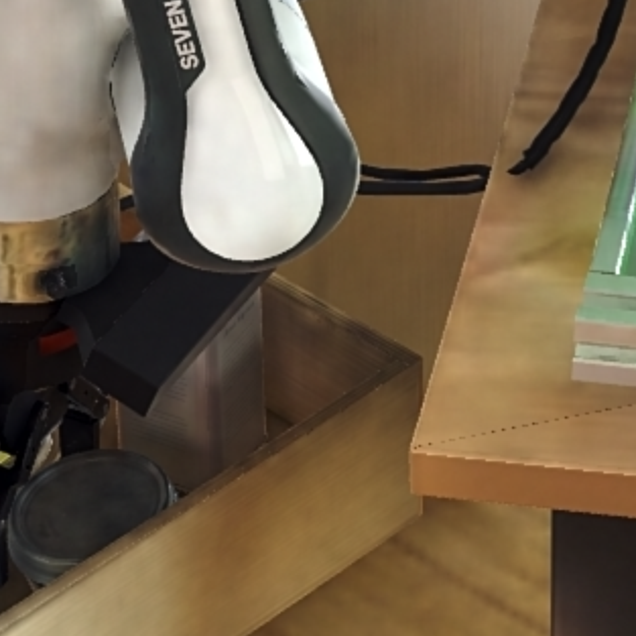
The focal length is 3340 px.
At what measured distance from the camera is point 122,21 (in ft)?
4.913

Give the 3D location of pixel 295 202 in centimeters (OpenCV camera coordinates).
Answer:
(-1.0, -5.0, 143.8)

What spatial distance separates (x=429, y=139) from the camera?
7.809ft

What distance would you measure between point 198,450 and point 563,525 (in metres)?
0.209

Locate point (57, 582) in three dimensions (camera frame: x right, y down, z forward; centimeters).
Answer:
(-12.3, 12.5, 158.6)

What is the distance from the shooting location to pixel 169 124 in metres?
1.418

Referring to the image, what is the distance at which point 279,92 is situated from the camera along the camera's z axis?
1.418 m

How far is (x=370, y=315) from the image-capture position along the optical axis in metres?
2.420

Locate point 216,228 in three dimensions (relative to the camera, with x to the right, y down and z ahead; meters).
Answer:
(-0.044, -0.039, 1.438)

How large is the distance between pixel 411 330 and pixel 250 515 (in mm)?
809

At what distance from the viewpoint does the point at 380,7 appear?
2.274 meters

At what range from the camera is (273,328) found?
178.9cm

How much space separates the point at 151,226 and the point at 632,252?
0.234 metres

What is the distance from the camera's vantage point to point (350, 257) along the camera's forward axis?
7.782 ft

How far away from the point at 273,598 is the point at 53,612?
0.166 metres

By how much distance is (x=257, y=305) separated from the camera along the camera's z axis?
5.721 ft

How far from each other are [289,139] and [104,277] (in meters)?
0.174
